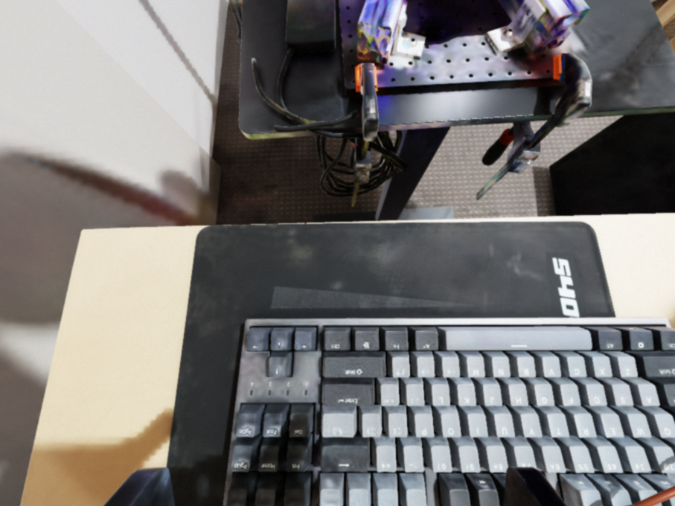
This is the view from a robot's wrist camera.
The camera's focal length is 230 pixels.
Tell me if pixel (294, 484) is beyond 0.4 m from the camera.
Nope
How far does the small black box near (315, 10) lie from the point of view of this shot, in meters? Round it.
0.32 m
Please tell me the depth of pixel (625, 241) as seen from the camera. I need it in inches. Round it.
8 in
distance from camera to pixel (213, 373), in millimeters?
210 mm
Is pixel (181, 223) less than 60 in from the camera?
Yep
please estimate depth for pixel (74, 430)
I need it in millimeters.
212 mm
